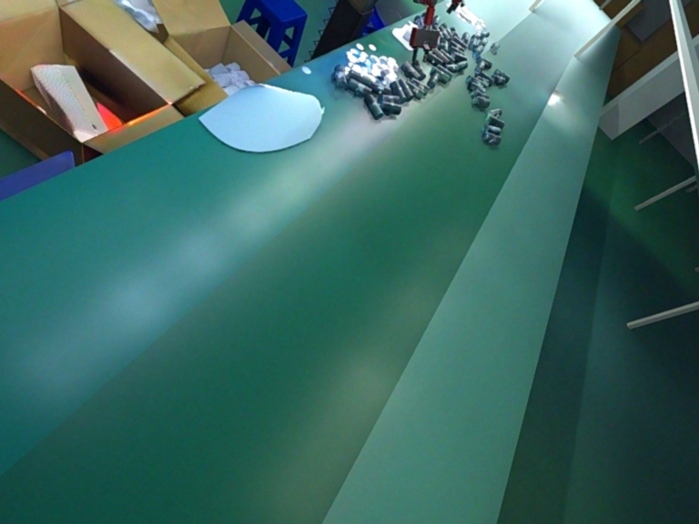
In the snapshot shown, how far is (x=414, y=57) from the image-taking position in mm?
2107

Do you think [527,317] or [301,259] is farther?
[527,317]

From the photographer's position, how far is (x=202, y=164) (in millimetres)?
1233

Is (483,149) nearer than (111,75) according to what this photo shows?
No

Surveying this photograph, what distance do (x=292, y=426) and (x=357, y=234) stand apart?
0.693 m

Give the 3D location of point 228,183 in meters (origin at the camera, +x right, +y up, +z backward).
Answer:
(-0.388, 0.254, -1.249)

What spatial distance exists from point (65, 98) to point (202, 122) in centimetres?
103.7

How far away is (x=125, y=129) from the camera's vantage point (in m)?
1.642

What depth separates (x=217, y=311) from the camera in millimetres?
1050

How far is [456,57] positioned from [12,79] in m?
2.350

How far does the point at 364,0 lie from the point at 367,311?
180.1 cm

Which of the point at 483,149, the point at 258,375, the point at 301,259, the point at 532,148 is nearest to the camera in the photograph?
the point at 258,375

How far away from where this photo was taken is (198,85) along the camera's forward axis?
1.901 metres

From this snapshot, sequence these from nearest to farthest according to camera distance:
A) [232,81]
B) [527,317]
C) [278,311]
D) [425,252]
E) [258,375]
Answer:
1. [258,375]
2. [278,311]
3. [425,252]
4. [527,317]
5. [232,81]

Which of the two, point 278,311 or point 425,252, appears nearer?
point 278,311

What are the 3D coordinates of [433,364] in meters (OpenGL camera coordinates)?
(0.288, -0.350, -1.327)

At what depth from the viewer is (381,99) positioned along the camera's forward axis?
1833mm

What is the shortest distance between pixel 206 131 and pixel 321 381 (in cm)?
89.6

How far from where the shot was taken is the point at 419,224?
1615 mm

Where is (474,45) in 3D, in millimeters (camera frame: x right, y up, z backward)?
(856, 1481, -2654)

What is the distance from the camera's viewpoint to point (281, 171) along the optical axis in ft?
4.526

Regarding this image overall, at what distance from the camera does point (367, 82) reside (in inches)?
71.40

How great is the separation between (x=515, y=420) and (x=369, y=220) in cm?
89.7
